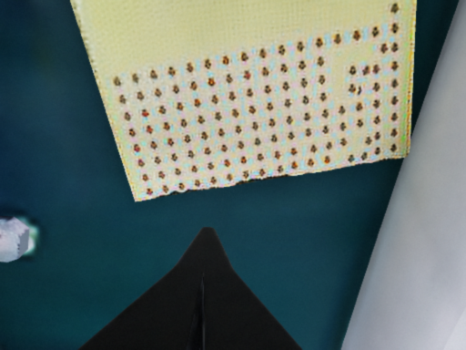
> Does the surface at (288,144) lie on the left-hand or right-hand side of the gripper?
right
> For the hand to aim right at the surface at (338,16), up or down according to its camera?
up
> In the eye-in-hand camera, how far vertically is the surface at (378,76) from the gripper's approach line? Roughly is fine.
0.05m up
> By how much should the gripper move forward to bring its tips level with the surface at (288,144)? Roughly is fine.
0.05m
